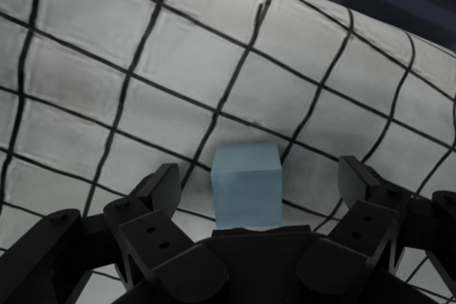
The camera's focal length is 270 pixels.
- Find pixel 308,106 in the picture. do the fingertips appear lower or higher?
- Lower.
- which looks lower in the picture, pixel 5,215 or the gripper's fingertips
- Pixel 5,215.
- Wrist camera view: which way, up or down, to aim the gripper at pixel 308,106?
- Up.
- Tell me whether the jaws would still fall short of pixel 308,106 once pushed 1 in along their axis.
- No.
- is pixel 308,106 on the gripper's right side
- Yes.
